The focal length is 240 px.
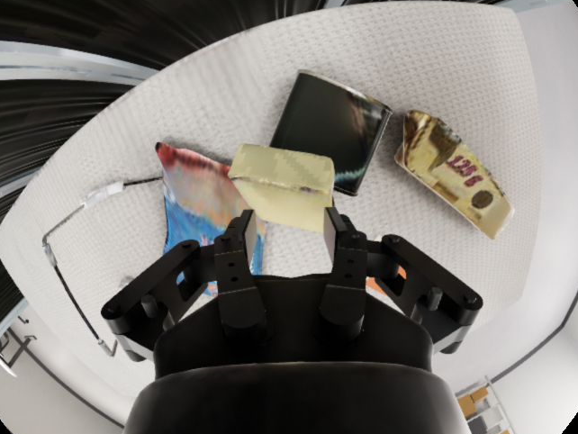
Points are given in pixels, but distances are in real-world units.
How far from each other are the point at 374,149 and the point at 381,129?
0.018 m

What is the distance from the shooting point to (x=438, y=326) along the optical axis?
66 mm

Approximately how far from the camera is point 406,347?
0.055m

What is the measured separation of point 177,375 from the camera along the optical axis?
0.098ft

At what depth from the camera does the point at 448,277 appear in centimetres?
7.8

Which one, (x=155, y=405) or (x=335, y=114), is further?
(x=335, y=114)

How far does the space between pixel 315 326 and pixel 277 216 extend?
6.03 inches

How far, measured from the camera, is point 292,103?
176 mm

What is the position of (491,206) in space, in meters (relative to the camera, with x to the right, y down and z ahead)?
(0.245, -0.010, 0.225)

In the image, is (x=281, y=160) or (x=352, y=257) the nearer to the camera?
(x=352, y=257)

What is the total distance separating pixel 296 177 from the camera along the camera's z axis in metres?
0.153

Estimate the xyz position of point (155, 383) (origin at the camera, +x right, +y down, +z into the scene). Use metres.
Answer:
(-0.022, 0.028, 0.030)

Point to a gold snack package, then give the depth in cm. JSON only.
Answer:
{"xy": [486, 211], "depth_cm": 22.8}

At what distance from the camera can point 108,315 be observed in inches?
2.44

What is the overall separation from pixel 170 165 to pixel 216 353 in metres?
0.220

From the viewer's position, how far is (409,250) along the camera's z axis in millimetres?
98

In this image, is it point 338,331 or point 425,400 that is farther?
point 338,331
